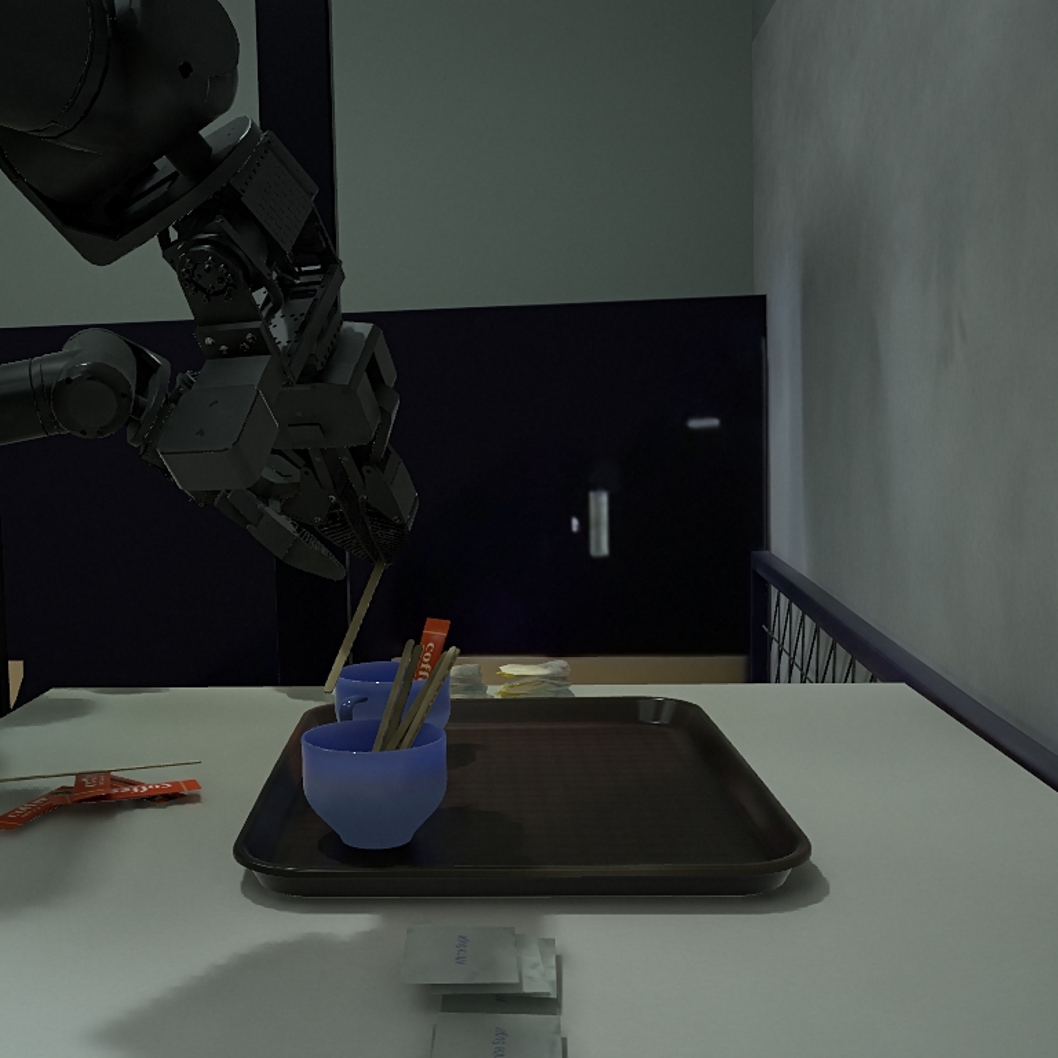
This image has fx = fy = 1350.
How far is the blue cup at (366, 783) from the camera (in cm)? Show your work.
Real span ≈ 8.3 cm
Edge pixels: (303, 783), (445, 783)
Span in the image = 445 - 303 = 142 px
Depth = focal length * real span / span in the image = 1350 * 8.3 / 142 = 78.9 cm
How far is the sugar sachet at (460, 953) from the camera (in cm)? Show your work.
Real span ≈ 4.9 cm
Edge pixels: (403, 953), (516, 953)
Span in the image = 516 - 403 = 113 px
Depth = focal length * real span / span in the image = 1350 * 4.9 / 113 = 58.5 cm
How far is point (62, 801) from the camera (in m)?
0.884
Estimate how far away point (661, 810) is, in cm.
83.8
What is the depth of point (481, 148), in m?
2.493
